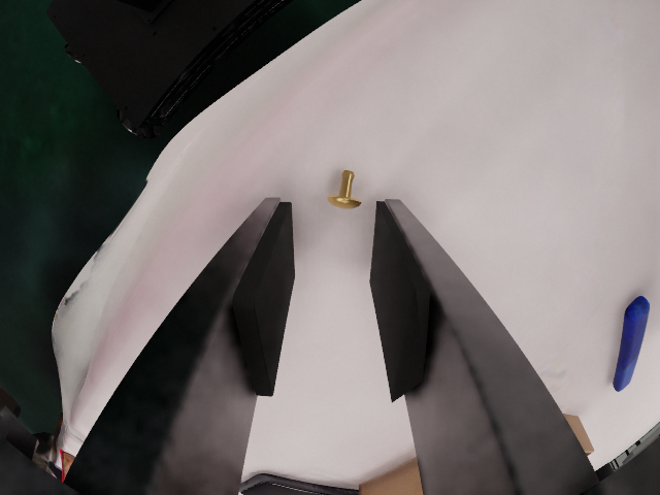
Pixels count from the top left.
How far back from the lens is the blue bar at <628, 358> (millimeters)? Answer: 104
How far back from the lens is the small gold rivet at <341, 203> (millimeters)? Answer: 69
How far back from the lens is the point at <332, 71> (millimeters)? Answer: 64
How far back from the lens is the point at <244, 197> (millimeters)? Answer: 77
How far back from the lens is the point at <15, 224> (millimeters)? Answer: 889
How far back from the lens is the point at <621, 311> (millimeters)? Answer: 101
